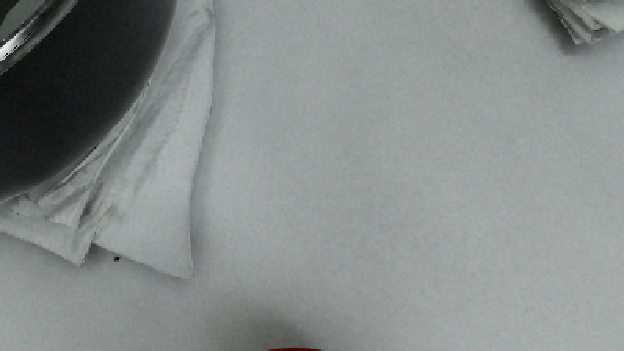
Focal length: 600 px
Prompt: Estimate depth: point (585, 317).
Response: 27.5 centimetres

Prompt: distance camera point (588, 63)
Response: 31.7 centimetres

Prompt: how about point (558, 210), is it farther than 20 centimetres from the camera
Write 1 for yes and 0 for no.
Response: 1

